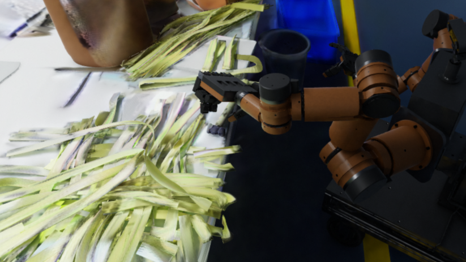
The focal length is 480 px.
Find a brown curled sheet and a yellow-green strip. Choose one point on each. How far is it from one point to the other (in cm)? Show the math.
Brown curled sheet: at (110, 9), depth ≈ 161.8 cm
Yellow-green strip: at (149, 58), depth ≈ 175.1 cm
Offset in the image plane ≈ 17.7 cm
Depth offset = 175.1 - 161.8 = 13.3 cm
Distance = sqrt(offset in the image plane^2 + depth offset^2) = sqrt(17.7^2 + 13.3^2) = 22.1 cm
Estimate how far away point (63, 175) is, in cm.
132.2
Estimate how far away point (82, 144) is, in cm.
141.3
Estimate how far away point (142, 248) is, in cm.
114.2
